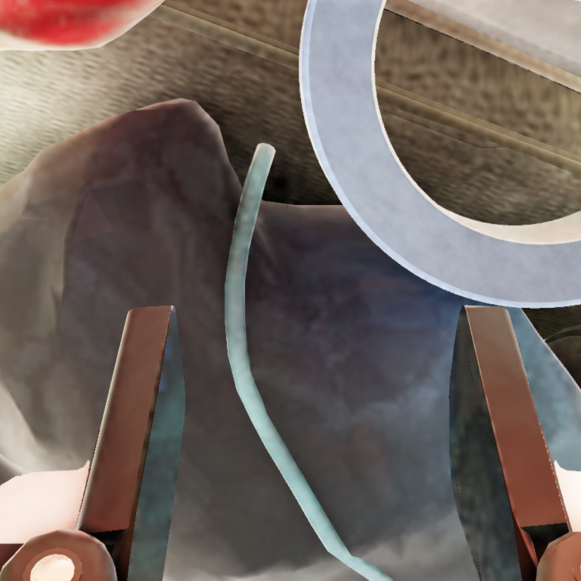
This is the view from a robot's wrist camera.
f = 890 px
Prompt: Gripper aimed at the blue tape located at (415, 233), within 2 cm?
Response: No

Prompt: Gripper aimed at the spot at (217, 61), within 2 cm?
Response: No

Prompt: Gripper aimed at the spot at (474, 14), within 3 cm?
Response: No

